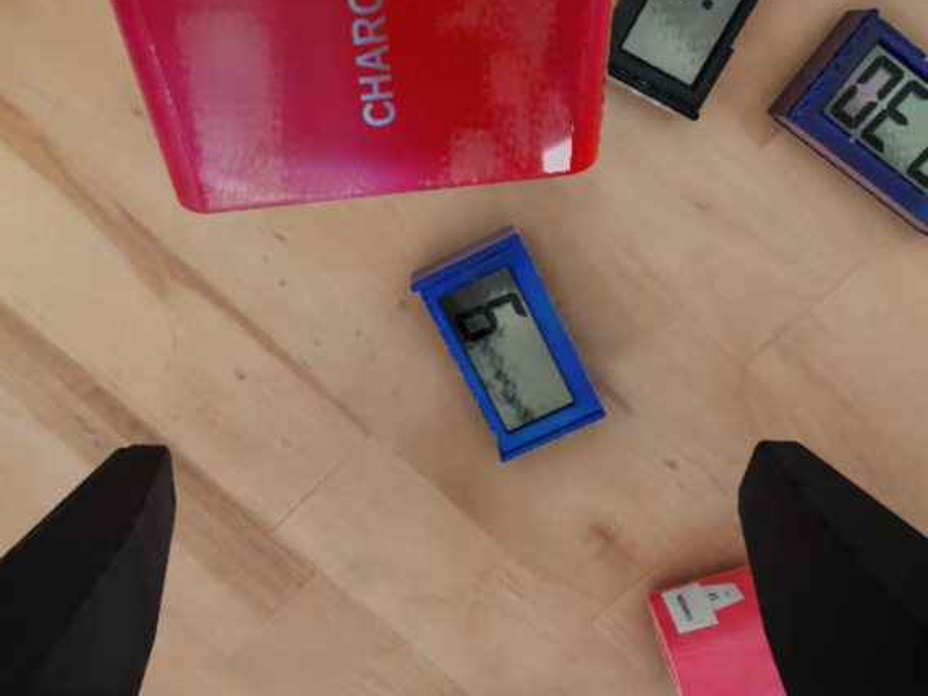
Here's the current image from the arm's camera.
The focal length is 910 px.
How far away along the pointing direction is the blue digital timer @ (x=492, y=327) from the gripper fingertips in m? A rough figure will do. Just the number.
0.13

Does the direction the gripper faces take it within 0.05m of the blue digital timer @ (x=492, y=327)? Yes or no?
no

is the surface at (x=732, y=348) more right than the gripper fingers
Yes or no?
yes

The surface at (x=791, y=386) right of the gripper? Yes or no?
yes

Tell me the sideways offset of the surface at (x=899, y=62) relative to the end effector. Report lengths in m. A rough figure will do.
right 0.12

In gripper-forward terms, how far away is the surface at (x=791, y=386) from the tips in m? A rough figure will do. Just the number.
0.13

